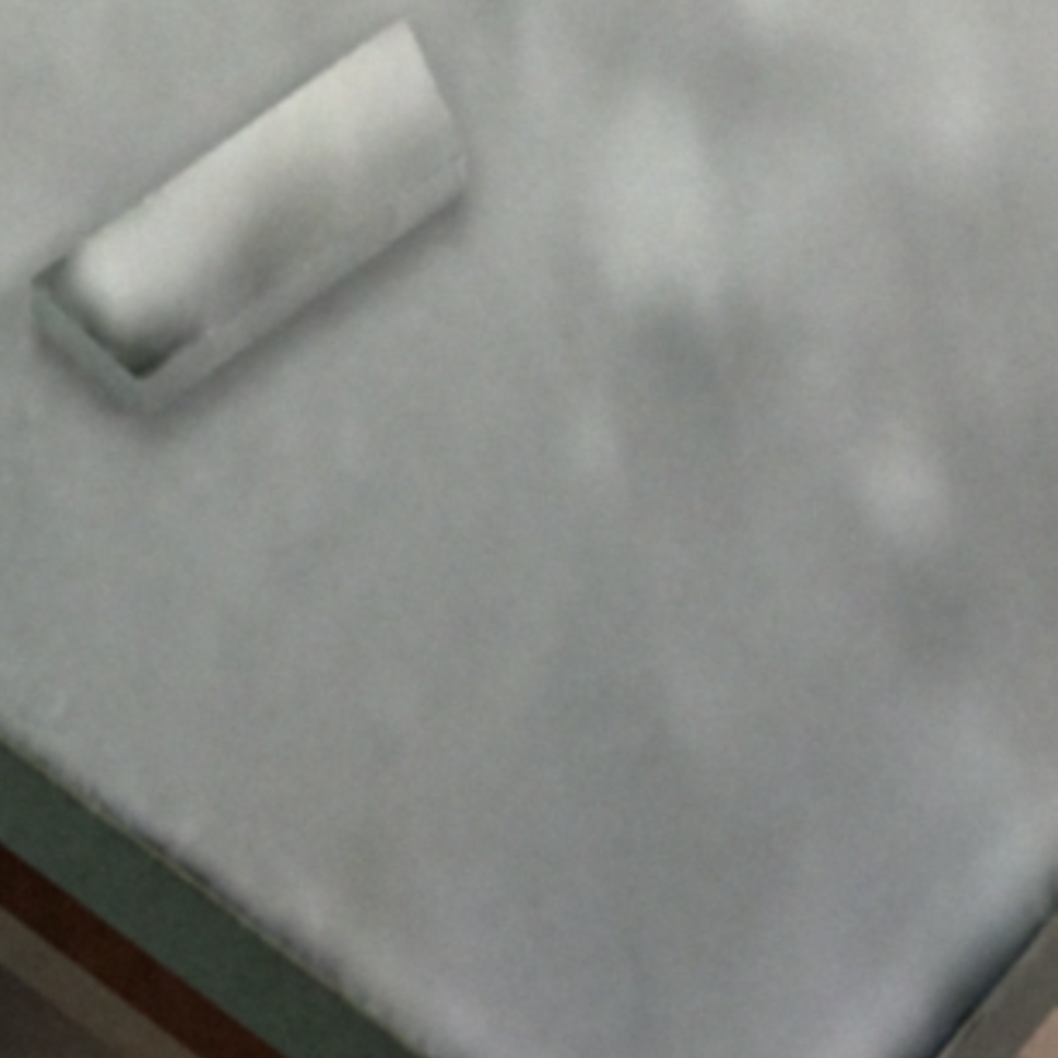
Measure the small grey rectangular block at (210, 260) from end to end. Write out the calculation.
Real size ≈ 16.6 cm
Edges: (74, 357), (440, 99)
Size in pixels = sqrt((440 - 74)^2 + (357 - 99)^2) = 448 px
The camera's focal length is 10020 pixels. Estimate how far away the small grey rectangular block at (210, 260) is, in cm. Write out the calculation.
Distance from the camera = focal length * real size / size in pixels = 10020 * 16.6 / 448 = 371.3 cm
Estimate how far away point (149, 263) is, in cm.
364.6
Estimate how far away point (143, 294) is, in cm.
364.1
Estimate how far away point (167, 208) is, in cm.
365.6
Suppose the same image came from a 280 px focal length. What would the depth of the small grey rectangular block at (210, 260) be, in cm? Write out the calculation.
Distance from the camera = focal length * real size / size in pixels = 280 * 16.6 / 448 = 10.4 cm
